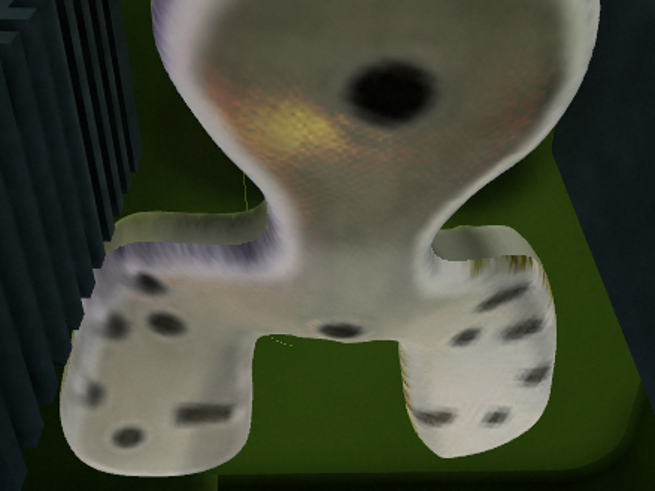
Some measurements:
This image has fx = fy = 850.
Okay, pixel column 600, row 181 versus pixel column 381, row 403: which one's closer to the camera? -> That would be pixel column 600, row 181.
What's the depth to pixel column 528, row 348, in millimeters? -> Somewhere near 114 millimetres.
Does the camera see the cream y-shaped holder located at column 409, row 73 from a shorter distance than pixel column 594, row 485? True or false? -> true
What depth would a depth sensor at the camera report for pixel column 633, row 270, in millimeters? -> The depth is 64 millimetres.
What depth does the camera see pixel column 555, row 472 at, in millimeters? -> Maybe 224 millimetres.
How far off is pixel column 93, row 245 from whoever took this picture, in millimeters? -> I'd say 72 millimetres.
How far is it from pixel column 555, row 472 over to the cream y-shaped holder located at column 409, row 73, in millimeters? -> They're about 187 millimetres apart.
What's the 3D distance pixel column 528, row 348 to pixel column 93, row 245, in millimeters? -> 64 millimetres
